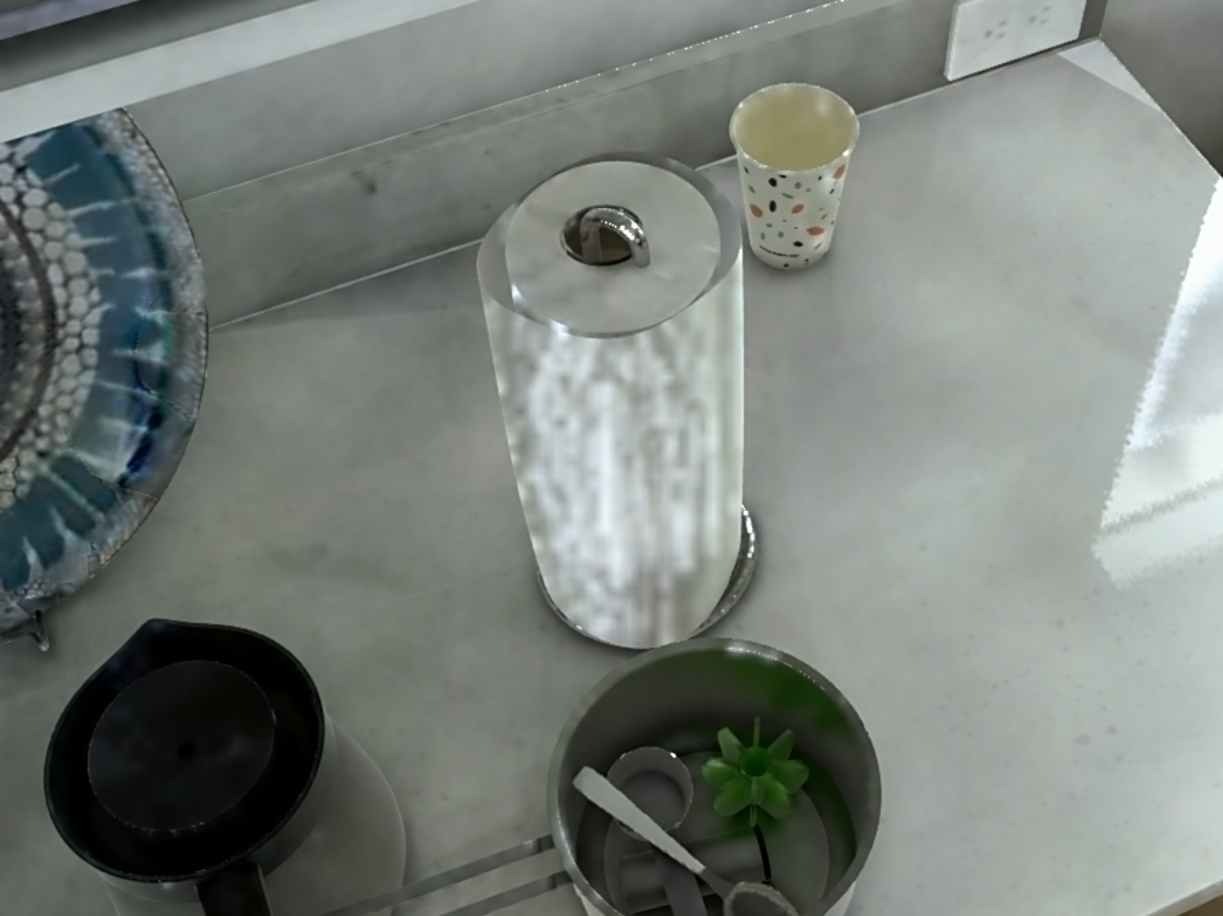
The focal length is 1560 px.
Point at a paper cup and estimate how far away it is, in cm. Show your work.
Location: (799, 199)
Endpoints: (794, 83), (794, 269)
Size in the image = 269 - 83 = 186 px
Physical size ~ 13.1 cm
Distance = focal length * physical size / size in the image = 1560 * 13.1 / 186 = 109.9 cm
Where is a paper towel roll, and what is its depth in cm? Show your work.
Location: (632, 442)
Endpoints: (501, 402), (743, 397)
Size in the image = sqrt((743 - 501)**2 + (402 - 397)**2) = 242 px
Physical size ~ 12.9 cm
Distance = focal length * physical size / size in the image = 1560 * 12.9 / 242 = 83.2 cm
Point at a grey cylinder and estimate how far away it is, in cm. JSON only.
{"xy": [741, 855], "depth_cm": 85.3}
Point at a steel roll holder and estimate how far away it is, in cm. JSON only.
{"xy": [640, 240], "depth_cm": 74.4}
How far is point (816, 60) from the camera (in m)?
1.154
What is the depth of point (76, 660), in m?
0.968
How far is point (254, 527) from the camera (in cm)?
101.9
